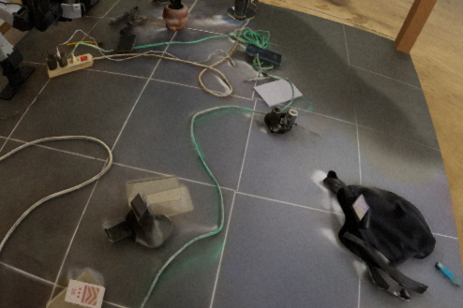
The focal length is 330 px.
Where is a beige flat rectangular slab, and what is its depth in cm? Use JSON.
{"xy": [179, 205], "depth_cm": 92.5}
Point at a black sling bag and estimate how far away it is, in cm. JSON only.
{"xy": [394, 237], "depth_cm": 90.4}
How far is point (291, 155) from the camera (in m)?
1.08
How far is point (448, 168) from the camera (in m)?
1.37
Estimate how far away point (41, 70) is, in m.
1.18
